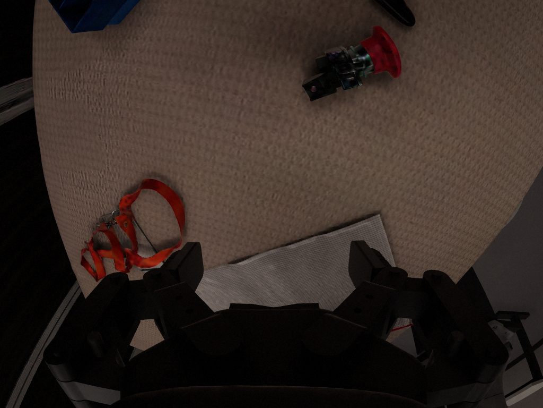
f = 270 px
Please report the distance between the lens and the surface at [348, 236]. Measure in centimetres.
26.8 cm
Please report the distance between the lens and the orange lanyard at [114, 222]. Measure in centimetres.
28.9 cm
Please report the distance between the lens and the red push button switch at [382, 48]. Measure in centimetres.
14.6 cm
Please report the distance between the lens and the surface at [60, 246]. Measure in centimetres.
39.7 cm
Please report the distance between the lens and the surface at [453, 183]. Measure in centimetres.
22.6 cm
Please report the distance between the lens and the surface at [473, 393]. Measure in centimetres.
4.7 cm
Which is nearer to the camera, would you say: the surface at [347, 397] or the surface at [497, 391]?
the surface at [347, 397]
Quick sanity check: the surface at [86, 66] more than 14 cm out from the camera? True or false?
true
